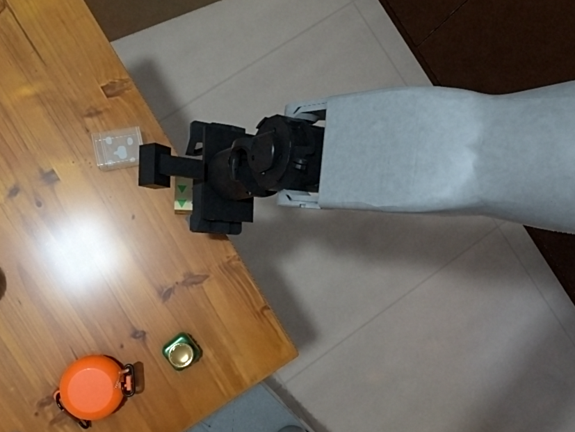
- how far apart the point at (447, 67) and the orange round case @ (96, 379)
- A straight line from the point at (447, 67) to the orange round case @ (96, 379) would be 123.3 centimetres long.
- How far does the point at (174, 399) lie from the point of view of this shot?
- The distance between the lens and the point at (174, 399) is 62.8 centimetres.
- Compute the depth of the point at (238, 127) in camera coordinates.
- From the viewpoint of this photo, the point at (238, 127) is 58.2 centimetres away.
